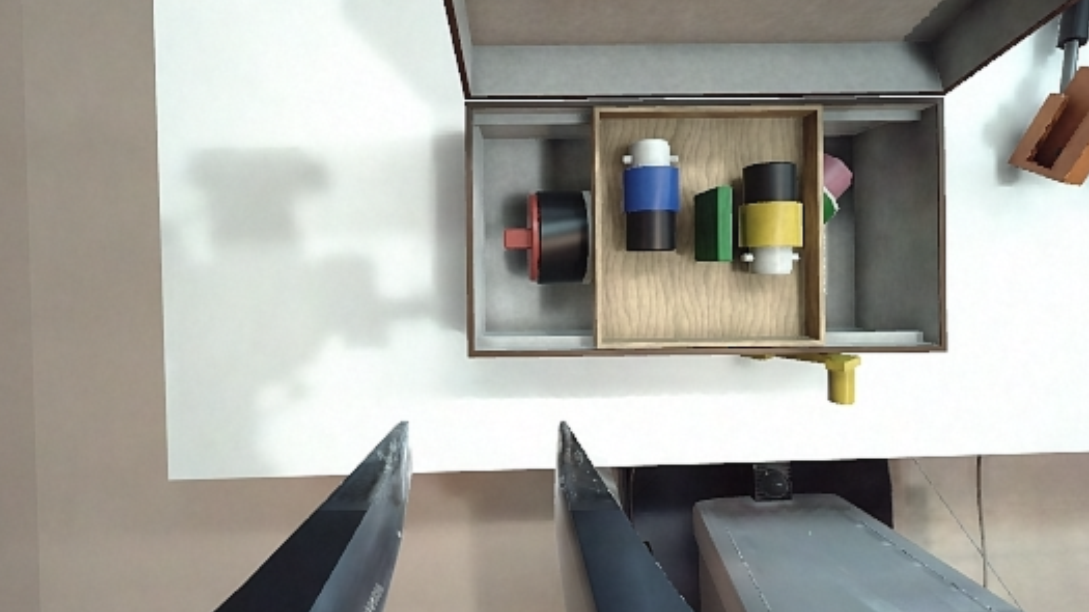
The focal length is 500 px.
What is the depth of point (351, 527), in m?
0.077
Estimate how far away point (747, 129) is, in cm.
30.1
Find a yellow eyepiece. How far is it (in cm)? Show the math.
Position in the image: (768, 212)
Opposite edges: (770, 161), (770, 273)
Size in the image = 273 - 161 = 112 px
True size ≈ 6.1 cm
Distance from the camera = focal length × true size / size in the image = 500 × 6.1 / 112 = 27.2 cm
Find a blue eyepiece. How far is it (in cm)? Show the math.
Position in the image: (646, 187)
Opposite edges: (650, 139), (650, 251)
Size in the image = 251 - 139 = 112 px
True size ≈ 6.1 cm
Distance from the camera = focal length × true size / size in the image = 500 × 6.1 / 112 = 27.2 cm
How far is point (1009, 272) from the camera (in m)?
0.373
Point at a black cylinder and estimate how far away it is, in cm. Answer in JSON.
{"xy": [521, 237], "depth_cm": 31.3}
